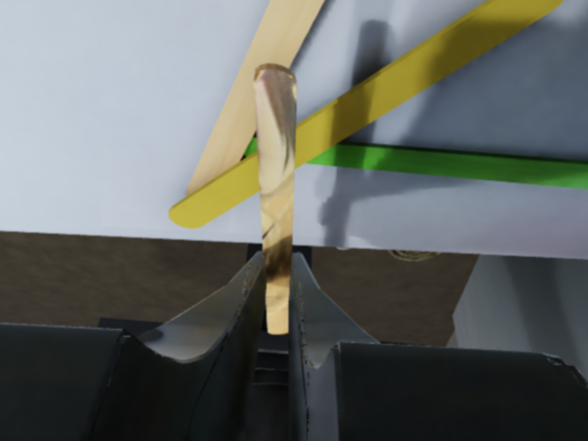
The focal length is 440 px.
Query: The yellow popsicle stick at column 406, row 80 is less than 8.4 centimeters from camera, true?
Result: No
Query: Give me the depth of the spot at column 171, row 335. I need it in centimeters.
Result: 7.7 centimeters
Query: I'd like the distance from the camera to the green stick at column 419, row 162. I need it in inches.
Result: 5.6 inches
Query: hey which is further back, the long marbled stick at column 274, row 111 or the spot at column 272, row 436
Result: The spot at column 272, row 436
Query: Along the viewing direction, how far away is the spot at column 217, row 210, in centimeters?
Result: 16.1 centimeters
